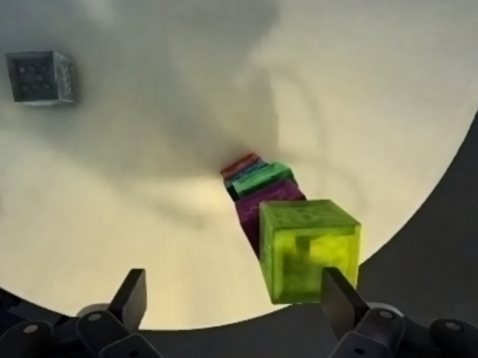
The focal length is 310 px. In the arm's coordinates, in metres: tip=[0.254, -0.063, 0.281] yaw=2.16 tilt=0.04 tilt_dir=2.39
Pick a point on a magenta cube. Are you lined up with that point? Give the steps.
Magenta cube: at (287, 188)
Spot straight below the gripper: (216, 179)
Offset right in the picture ≈ 0.057 m
Offset up in the picture ≈ 0.024 m, after correcting for the viewing angle (in raw pixels, the point is below the landing spot)
Picture right, in the arm's axes = (cos(yaw), sin(yaw)) = (cos(2.16), sin(2.16)) = (-0.556, 0.831)
Picture up, in the arm's axes = (-sin(yaw), cos(yaw)) = (-0.831, -0.556)
Move = offset right * picture right + offset up * picture up = 0.057 * (-0.556, 0.831) + 0.024 * (-0.831, -0.556) = (-0.052, 0.034) m
Target = tip + move = (0.254, -0.063) + (-0.052, 0.034) = (0.202, -0.029) m
Distance to move = sqrt((-0.052)^2 + 0.034^2) = 0.062 m
Lined up (within 0.02 m)? 0.062 >= 0.02, so no
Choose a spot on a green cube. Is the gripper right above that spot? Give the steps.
Green cube: at (243, 187)
Spot straight below the gripper: (216, 179)
Offset right in the picture ≈ 0.024 m
Offset up in the picture ≈ 0.016 m, after correcting for the viewing angle (in raw pixels, the point is below the landing spot)
Picture right, in the arm's axes = (cos(yaw), sin(yaw)) = (cos(2.16), sin(2.16)) = (-0.556, 0.831)
Picture up, in the arm's axes = (-sin(yaw), cos(yaw)) = (-0.831, -0.556)
Move = offset right * picture right + offset up * picture up = 0.024 * (-0.556, 0.831) + 0.016 * (-0.831, -0.556) = (-0.027, 0.011) m
Target = tip + move = (0.254, -0.063) + (-0.027, 0.011) = (0.227, -0.052) m
Distance to move = sqrt((-0.027)^2 + 0.011^2) = 0.029 m
Lined up (within 0.02 m)? 0.029 >= 0.02, so no
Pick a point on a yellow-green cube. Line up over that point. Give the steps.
Yellow-green cube: at (282, 255)
Spot straight below the gripper: (216, 179)
Offset right in the picture ≈ 0.034 m
Offset up in the picture ≈ -0.002 m
Picture right, in the arm's axes = (cos(yaw), sin(yaw)) = (cos(2.16), sin(2.16)) = (-0.556, 0.831)
Picture up, in the arm's axes = (-sin(yaw), cos(yaw)) = (-0.831, -0.556)
Move = offset right * picture right + offset up * picture up = 0.034 * (-0.556, 0.831) + (-0.002) * (-0.831, -0.556) = (-0.017, 0.029) m
Target = tip + move = (0.254, -0.063) + (-0.017, 0.029) = (0.237, -0.034) m
Distance to move = sqrt((-0.017)^2 + 0.029^2) = 0.034 m
Already lined up (within 0.02 m)? 0.034 >= 0.02, so no
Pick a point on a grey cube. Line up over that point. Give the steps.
Grey cube: at (48, 67)
Spot straight below the gripper: (216, 179)
Offset right in the picture ≈ -0.197 m
Offset up in the picture ≈ 0.144 m
Picture right, in the arm's axes = (cos(yaw), sin(yaw)) = (cos(2.16), sin(2.16)) = (-0.556, 0.831)
Picture up, in the arm's axes = (-sin(yaw), cos(yaw)) = (-0.831, -0.556)
Move = offset right * picture right + offset up * picture up = -0.197 * (-0.556, 0.831) + 0.144 * (-0.831, -0.556) = (-0.010, -0.244) m
Target = tip + move = (0.254, -0.063) + (-0.010, -0.244) = (0.244, -0.307) m
Distance to move = sqrt((-0.010)^2 + (-0.244)^2) = 0.244 m
Already lined up (within 0.02 m)? 0.244 >= 0.02, so no
